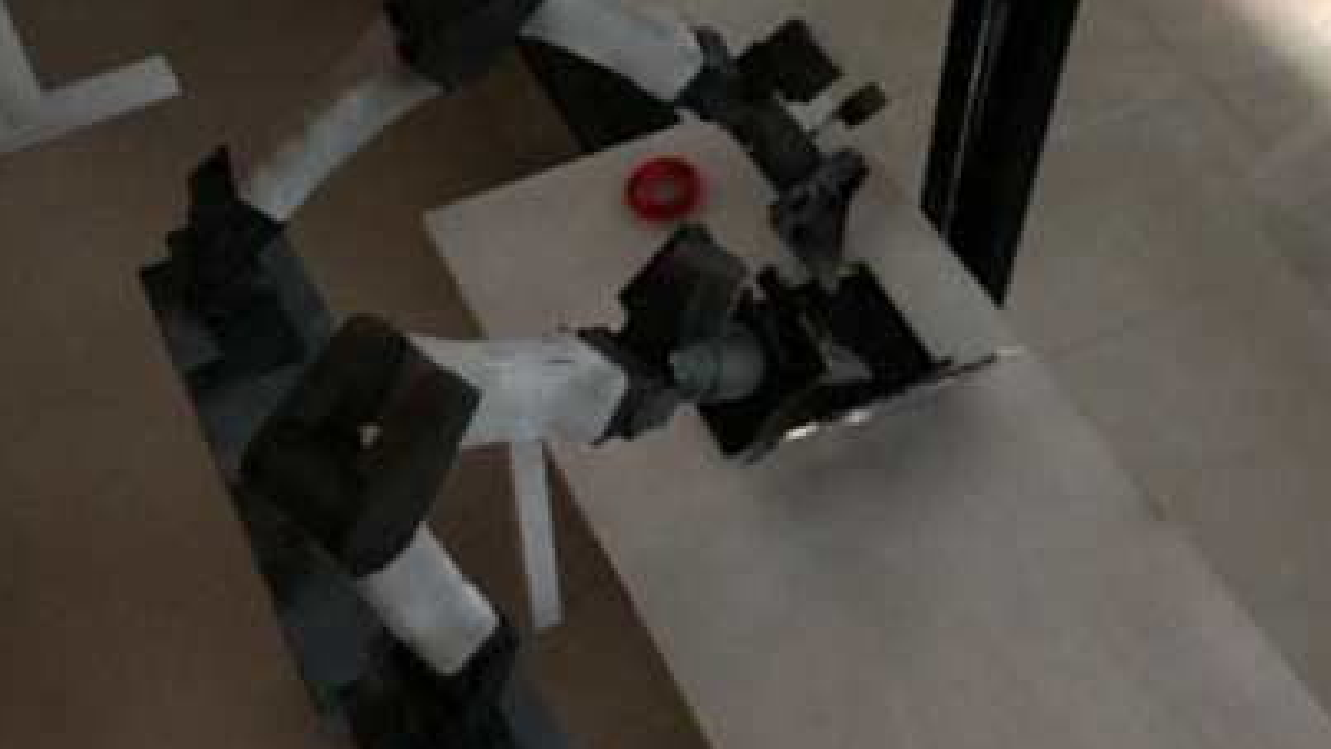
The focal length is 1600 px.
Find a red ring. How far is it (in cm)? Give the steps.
Location: (642, 176)
Edges: (630, 204), (696, 171)
Apparent size = √((696 - 630)² + (204 - 171)²) = 74 px
True size ≈ 7.8 cm
Distance from the camera = focal length · true size / apparent size = 1600 · 7.8 / 74 = 168.6 cm
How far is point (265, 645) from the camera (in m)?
2.14
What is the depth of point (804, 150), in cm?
148.6
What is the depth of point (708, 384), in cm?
117.1
